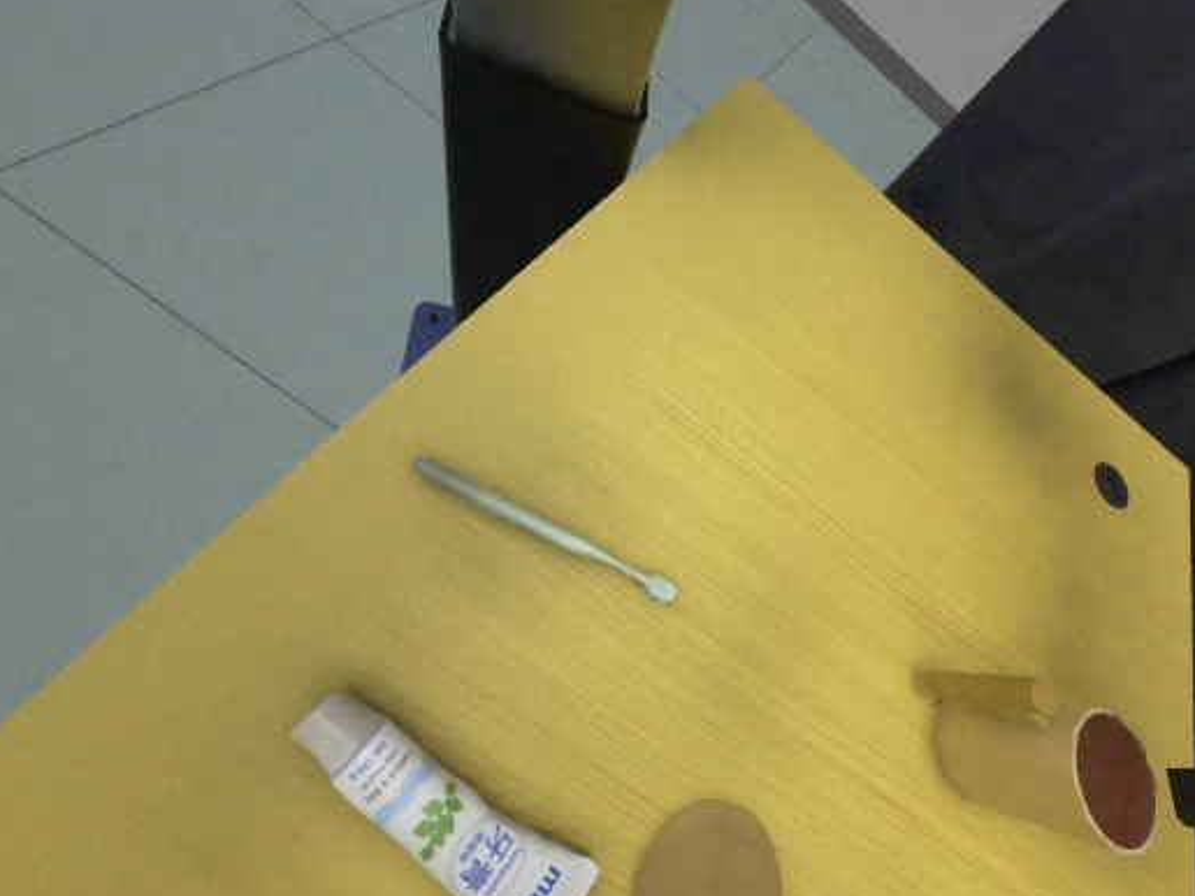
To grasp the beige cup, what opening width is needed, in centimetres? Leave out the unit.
8

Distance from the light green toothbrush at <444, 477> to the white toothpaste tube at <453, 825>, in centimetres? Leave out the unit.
18

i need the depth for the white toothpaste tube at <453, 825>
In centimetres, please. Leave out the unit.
23

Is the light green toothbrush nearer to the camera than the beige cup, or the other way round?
light green toothbrush

